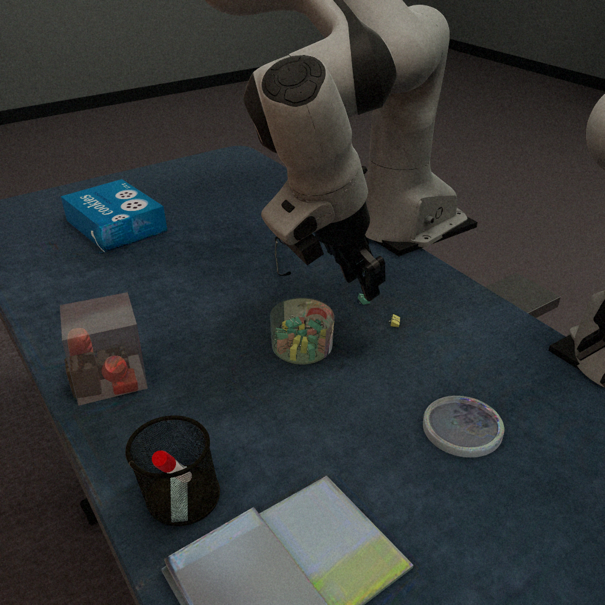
Operator: camera distance: the black mesh pen holder at pixel 198,503 less than the blue box at pixel 133,211?
a) Yes
b) No
Robot: a
Operator: Next, the distance between the transparent box at pixel 107,347 and the blue box at pixel 133,211.
a) 2169 mm
b) 1288 mm
c) 455 mm
d) 765 mm
Robot: c
Operator: What is the Euclidean distance between point 562,305 and the black mesh pen holder at pixel 198,503?
a) 1995 mm
b) 5979 mm
c) 1152 mm
d) 3454 mm
Robot: a
Operator: Less than 2000 mm between the lens and the transparent box at pixel 107,347?
a) Yes
b) No
Robot: a
